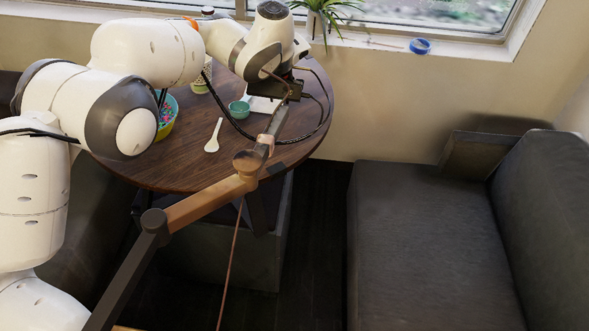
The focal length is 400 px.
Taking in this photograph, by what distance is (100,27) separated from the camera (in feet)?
1.87

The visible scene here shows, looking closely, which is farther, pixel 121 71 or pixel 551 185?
pixel 551 185

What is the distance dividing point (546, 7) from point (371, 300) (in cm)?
133.5

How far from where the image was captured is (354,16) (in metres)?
1.89

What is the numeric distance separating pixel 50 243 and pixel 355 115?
5.623ft

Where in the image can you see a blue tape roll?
(428, 46)

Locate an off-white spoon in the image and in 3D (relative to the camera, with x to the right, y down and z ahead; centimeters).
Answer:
(215, 147), at (-21.0, -4.8, 106.3)

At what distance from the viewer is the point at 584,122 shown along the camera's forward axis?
176.7 cm

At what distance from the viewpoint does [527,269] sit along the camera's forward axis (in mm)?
1534

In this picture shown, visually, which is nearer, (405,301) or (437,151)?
(405,301)

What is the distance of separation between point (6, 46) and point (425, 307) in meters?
2.26

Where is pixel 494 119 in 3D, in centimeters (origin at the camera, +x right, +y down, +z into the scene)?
(101.0, -23.0, 202.0)

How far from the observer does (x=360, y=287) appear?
1.56 meters

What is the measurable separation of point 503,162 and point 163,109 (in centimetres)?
148.4

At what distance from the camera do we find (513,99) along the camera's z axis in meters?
1.92

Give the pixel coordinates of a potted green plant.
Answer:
(315, 26)

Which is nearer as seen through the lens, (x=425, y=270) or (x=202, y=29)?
(x=202, y=29)

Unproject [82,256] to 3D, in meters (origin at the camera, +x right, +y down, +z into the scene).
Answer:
(-0.853, 0.364, 1.613)

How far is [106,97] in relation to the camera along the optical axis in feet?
1.69

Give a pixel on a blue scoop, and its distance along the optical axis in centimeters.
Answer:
[239,108], 116.4 centimeters

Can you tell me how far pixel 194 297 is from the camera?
1858 mm
